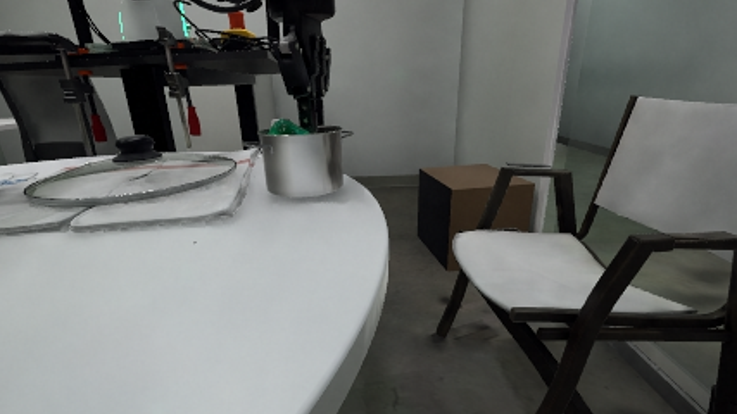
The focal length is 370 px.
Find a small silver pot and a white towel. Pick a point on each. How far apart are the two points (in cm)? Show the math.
Small silver pot: at (311, 169), depth ≈ 38.0 cm
White towel: at (0, 214), depth ≈ 35.8 cm
Difference in the image plane ≈ 30.6 cm
Depth difference = 38.0 - 35.8 = 2.2 cm
Total distance = sqrt(difference in the image plane^2 + depth difference^2) = sqrt(30.6^2 + 2.2^2) = 30.7 cm
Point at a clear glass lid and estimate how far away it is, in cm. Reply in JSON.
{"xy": [142, 171], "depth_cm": 41.8}
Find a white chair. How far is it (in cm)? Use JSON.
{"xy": [656, 166], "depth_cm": 89.5}
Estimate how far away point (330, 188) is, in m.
0.398
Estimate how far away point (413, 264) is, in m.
1.706
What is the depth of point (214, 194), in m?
0.395
